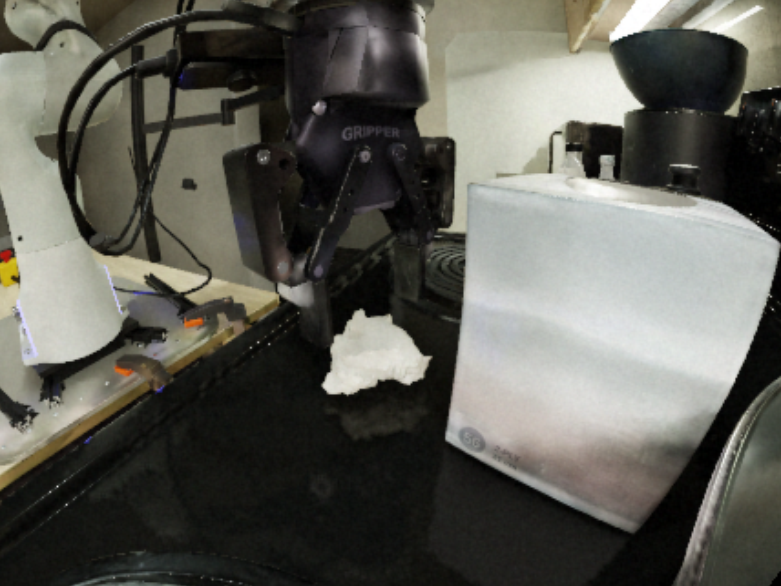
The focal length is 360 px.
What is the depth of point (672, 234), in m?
0.075
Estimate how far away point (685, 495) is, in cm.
9.7
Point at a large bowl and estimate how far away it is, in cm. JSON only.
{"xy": [654, 53], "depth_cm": 35.4}
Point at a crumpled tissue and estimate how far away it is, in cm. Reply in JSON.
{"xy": [393, 349], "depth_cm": 19.8}
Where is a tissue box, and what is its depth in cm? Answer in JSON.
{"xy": [595, 351], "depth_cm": 10.0}
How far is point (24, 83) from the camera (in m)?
0.227
